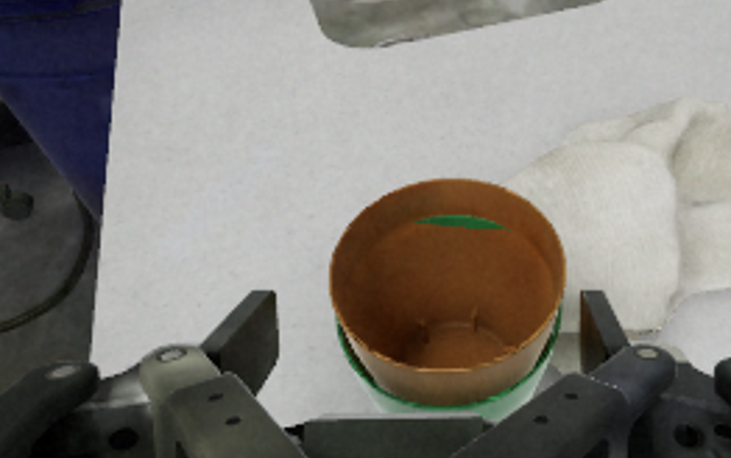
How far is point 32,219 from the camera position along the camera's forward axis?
1.672 m

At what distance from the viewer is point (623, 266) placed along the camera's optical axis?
0.265 m

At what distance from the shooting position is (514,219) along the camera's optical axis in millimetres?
221

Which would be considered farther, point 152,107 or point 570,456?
point 152,107

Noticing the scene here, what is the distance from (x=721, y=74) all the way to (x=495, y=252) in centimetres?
28.0

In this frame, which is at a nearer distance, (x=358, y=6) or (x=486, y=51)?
(x=486, y=51)

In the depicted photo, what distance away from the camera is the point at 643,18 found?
44.8 centimetres

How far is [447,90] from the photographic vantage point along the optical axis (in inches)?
16.36

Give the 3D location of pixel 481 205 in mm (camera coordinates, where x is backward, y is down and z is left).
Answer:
(-228, -9, -45)

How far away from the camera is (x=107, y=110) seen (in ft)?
3.850

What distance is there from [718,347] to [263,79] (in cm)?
34.0

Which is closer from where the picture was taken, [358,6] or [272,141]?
[272,141]

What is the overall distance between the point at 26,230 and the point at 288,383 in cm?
155.1

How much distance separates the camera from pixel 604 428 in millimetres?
101

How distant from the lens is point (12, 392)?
0.437ft

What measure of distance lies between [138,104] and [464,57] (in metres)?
0.229

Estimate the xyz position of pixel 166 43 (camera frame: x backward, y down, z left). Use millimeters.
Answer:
(-497, -147, 150)
